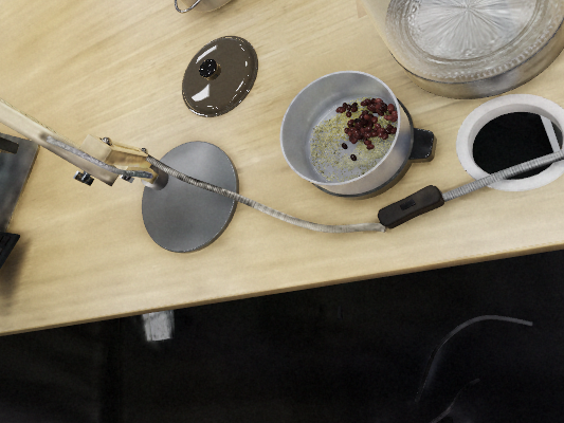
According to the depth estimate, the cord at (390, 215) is sixty centimetres from the camera.
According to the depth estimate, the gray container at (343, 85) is sixty-three centimetres from the camera.
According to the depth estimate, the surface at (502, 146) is one hundred thirty-eight centimetres from the camera.
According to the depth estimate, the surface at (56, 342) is one hundred fifty centimetres from the camera.
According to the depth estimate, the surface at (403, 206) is fifty-nine centimetres from the camera.
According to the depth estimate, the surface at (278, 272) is sixty-five centimetres from the camera.
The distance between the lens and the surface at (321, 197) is sixty-five centimetres.
